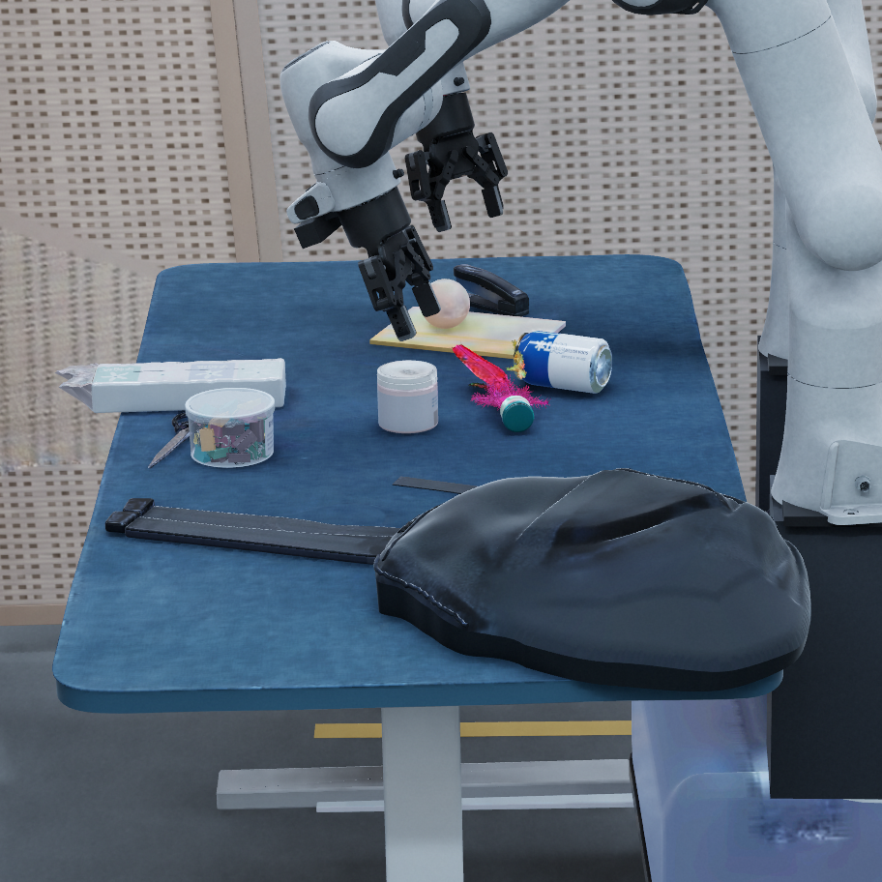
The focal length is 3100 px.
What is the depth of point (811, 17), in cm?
317.7
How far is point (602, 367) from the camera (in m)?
3.733
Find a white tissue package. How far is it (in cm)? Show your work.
Pixel: (141, 389)
Edges: (61, 388), (286, 383)
Apparent span = √((286 - 61)² + (388 - 383)²) = 225 px
True span ≈ 26.8 cm
Depth = focal length × true span / apparent span = 3100 × 26.8 / 225 = 369.2 cm
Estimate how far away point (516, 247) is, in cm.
461.7
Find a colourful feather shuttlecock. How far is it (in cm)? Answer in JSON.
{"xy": [516, 413], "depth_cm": 359.0}
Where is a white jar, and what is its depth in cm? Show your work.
Pixel: (415, 419)
Edges: (378, 407), (438, 406)
Apparent span = √((438 - 378)² + (407 - 406)²) = 60 px
True span ≈ 7.0 cm
Depth = focal length × true span / apparent span = 3100 × 7.0 / 60 = 361.7 cm
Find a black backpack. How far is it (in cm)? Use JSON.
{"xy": [714, 559], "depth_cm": 304.3}
